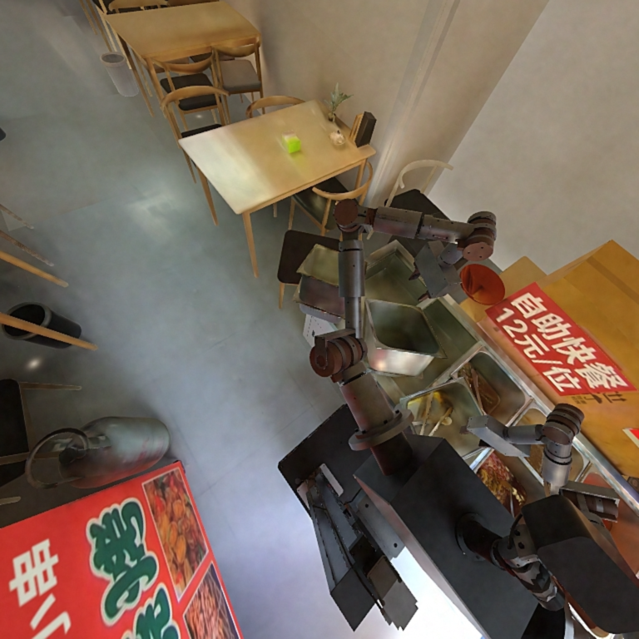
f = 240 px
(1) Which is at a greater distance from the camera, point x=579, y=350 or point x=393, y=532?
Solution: point x=579, y=350
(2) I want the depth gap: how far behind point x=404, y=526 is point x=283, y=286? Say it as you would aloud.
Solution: one thousand two hundred ninety-four millimetres
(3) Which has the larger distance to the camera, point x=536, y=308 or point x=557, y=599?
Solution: point x=536, y=308
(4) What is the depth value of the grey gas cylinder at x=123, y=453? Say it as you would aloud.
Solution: one thousand one hundred thirty-one millimetres
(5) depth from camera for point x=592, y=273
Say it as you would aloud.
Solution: nine hundred forty-nine millimetres
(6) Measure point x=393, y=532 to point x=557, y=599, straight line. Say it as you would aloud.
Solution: four hundred twenty-two millimetres
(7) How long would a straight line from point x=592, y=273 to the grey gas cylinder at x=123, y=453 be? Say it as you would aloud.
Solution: two thousand one hundred seventy millimetres
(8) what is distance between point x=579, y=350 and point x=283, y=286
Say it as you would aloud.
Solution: one thousand five hundred seventy-six millimetres
